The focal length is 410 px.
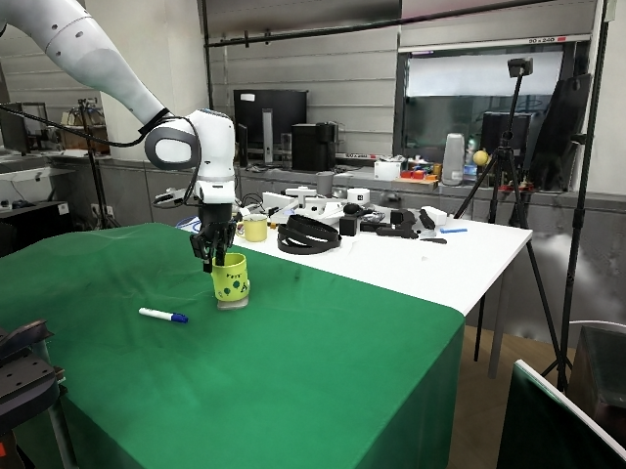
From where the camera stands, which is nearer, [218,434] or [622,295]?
[218,434]

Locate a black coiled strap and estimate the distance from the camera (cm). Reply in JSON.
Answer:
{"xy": [295, 250], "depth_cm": 138.0}

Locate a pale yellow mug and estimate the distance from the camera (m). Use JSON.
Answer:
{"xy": [251, 228], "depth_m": 1.483}

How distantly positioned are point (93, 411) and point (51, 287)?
1.903ft

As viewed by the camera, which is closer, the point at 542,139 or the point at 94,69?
the point at 94,69

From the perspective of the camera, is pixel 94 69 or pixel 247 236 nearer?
pixel 94 69

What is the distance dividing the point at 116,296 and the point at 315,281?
0.519 m

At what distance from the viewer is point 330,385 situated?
0.722m

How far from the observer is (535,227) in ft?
6.461

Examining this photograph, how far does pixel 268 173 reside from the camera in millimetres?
2582

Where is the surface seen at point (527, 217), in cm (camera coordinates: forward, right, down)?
(197.2, 104.0, -8.3)

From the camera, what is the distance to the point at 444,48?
87.62 inches

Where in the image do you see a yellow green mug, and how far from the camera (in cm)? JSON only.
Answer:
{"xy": [232, 278], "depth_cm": 98.1}

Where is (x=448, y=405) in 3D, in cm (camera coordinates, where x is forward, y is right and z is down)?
(94.1, 31.3, 39.5)

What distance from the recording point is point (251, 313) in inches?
37.97

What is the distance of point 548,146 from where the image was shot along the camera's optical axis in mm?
1985

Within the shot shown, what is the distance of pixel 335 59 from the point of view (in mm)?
2527

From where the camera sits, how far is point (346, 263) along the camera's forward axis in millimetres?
1308

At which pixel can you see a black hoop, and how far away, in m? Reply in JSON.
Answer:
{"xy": [298, 226], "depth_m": 1.387}

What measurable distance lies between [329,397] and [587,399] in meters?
0.909

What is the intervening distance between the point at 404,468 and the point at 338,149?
2186 millimetres
